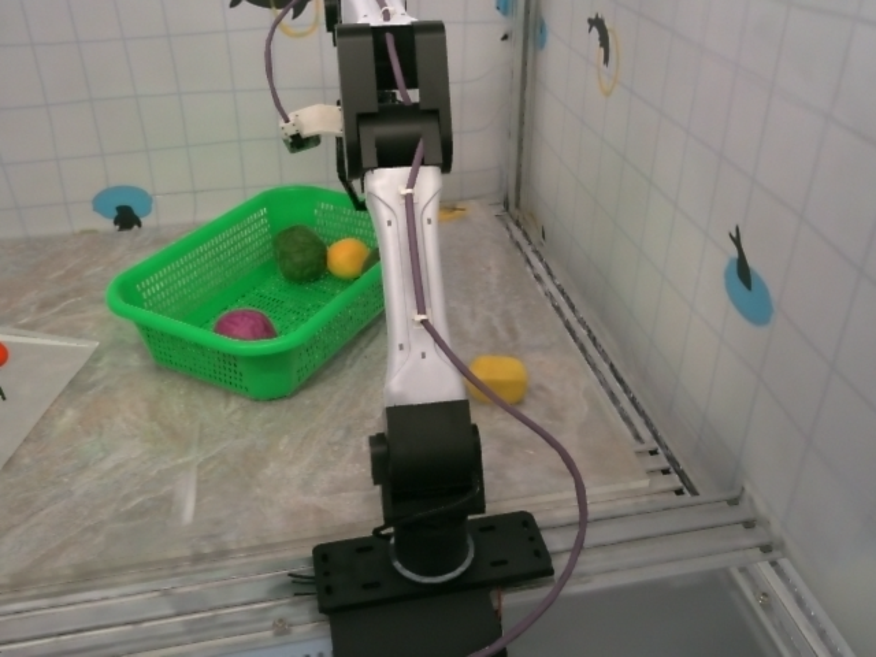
Tell me if the green produce would slide into a 4.8cm opening without touching the sides. True or false?
false

Compute the norm of the vector from the green plastic basket near <279, 374> to the green produce near <303, 241>. (Unit: cm) Leave out the unit.
28.4

